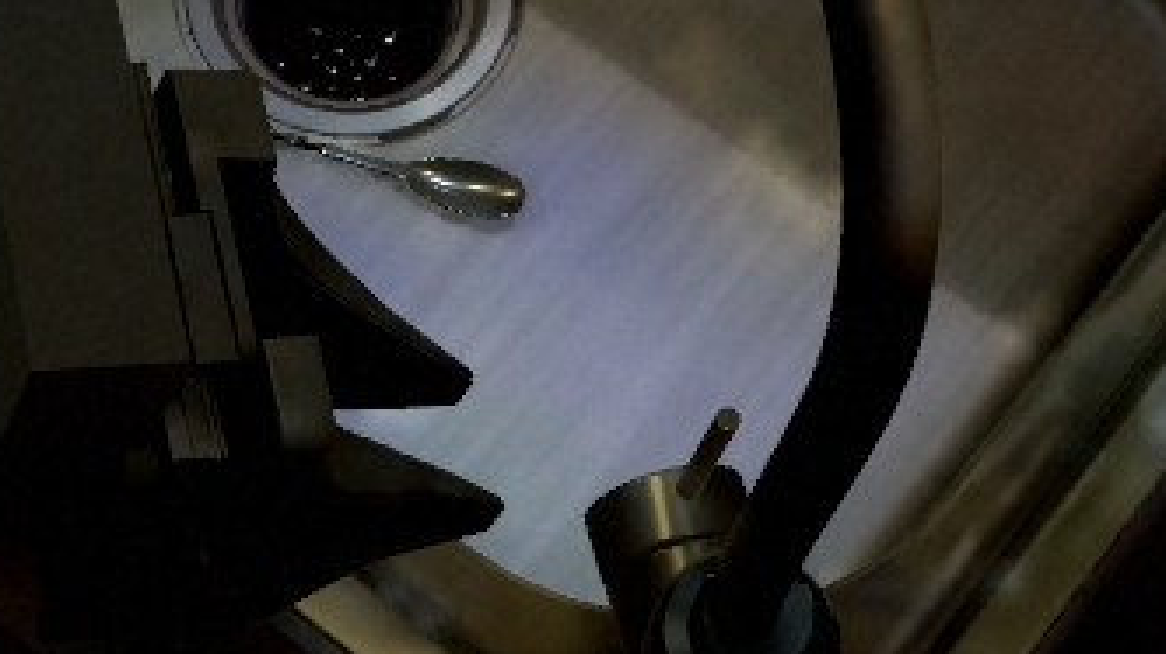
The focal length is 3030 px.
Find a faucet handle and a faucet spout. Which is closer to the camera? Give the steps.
Faucet handle: pixel (656, 508), depth ~ 68.1 cm
Faucet spout: pixel (877, 19), depth ~ 47.2 cm
Compare the depths: 47.2 < 68.1
Answer: faucet spout
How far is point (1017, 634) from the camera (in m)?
0.71
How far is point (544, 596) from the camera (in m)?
0.72
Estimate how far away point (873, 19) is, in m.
0.47
